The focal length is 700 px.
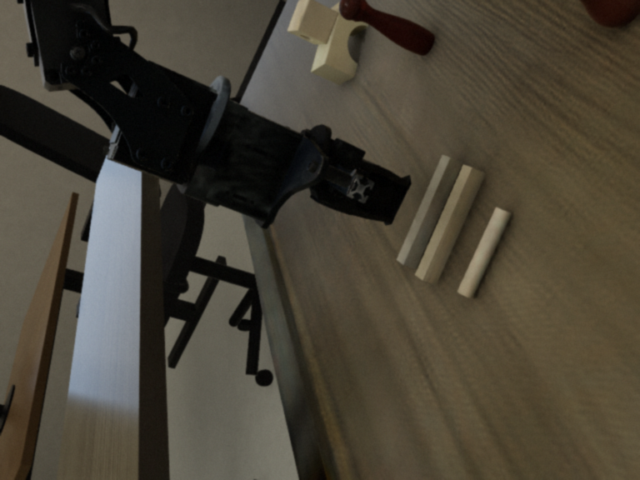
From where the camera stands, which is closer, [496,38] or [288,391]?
[496,38]

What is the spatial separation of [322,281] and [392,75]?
6.54 inches

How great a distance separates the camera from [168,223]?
228.0 centimetres

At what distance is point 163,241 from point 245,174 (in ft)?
6.537

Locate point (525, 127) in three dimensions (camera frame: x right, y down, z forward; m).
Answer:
(0.109, -0.059, 0.370)

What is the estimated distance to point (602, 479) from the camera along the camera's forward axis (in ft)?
0.866

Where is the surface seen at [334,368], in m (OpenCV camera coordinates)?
(0.010, 0.088, 0.477)

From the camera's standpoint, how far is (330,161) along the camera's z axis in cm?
33.3

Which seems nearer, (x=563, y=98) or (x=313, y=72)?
(x=563, y=98)

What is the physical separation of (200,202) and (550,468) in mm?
1962

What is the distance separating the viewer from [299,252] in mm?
593

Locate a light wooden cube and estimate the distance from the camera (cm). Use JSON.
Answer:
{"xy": [317, 29], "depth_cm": 59.3}

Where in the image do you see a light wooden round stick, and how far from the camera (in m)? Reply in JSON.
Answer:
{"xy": [476, 272], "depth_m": 0.360}

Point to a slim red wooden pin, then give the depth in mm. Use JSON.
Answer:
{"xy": [396, 29], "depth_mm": 479}

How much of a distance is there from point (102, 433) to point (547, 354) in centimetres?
27.6

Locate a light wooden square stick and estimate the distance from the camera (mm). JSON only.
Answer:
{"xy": [444, 240], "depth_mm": 392}

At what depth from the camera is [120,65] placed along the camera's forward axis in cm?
29.5

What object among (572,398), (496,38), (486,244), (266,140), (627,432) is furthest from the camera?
(496,38)

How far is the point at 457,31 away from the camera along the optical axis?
467 mm

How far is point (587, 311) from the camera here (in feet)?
0.968

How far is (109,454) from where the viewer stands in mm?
400
